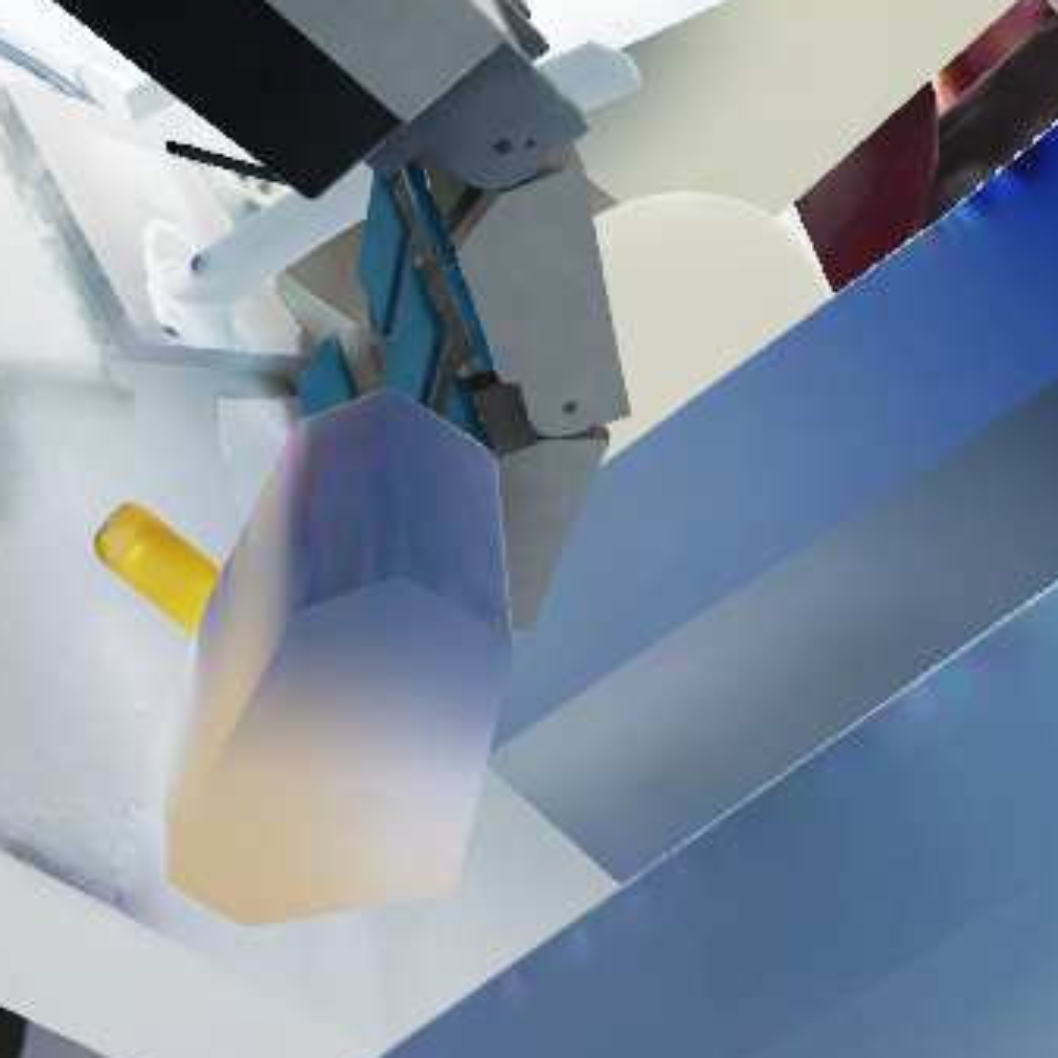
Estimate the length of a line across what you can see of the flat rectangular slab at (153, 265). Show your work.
Real size: about 6.0 cm
Endpoints: (131, 360), (182, 144)
Size in the image = sqrt((182 - 131)^2 + (360 - 144)^2) = 222 px
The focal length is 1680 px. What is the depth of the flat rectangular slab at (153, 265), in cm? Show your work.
Distance from the camera = focal length * real size / size in the image = 1680 * 6.0 / 222 = 45.4 cm
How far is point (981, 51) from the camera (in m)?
1.175
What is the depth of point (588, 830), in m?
0.419
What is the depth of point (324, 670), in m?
0.293
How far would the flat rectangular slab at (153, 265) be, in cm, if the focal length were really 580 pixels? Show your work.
Distance from the camera = focal length * real size / size in the image = 580 * 6.0 / 222 = 15.7 cm
